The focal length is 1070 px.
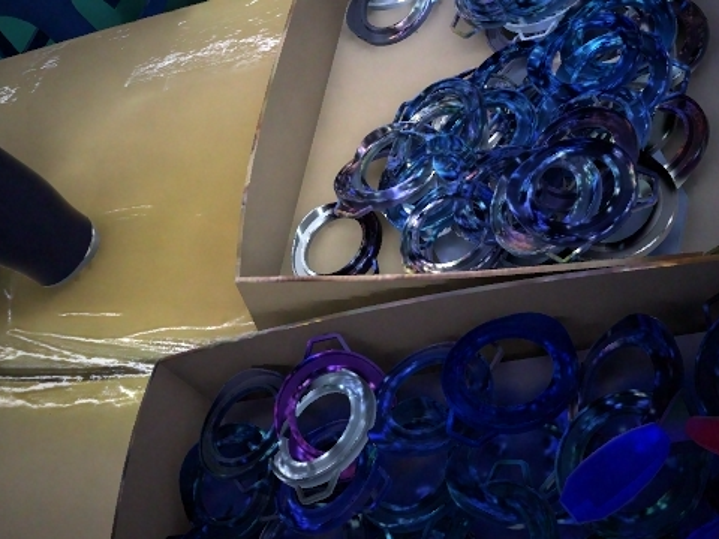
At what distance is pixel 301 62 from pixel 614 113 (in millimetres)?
265

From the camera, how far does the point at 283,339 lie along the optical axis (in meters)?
0.629

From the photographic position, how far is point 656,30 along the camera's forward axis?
2.146 ft

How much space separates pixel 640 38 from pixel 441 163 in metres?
0.145

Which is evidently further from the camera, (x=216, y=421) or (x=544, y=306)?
(x=216, y=421)

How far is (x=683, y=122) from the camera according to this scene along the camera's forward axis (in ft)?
2.007

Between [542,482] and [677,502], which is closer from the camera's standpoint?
[677,502]

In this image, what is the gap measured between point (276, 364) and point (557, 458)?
0.202 metres

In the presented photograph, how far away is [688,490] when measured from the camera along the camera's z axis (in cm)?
47.3

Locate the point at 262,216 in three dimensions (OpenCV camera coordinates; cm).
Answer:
(-6.6, -3.7, 73.4)

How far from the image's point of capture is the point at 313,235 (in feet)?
2.443

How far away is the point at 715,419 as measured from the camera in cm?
44.7

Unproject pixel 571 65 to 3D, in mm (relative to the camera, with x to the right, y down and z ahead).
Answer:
(134, -129, 673)

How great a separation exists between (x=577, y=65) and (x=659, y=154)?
0.087 metres

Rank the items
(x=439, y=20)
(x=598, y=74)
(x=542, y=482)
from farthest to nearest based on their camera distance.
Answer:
(x=439, y=20)
(x=598, y=74)
(x=542, y=482)

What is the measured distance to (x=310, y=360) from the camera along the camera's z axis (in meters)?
0.609

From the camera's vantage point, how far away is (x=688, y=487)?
0.473 metres
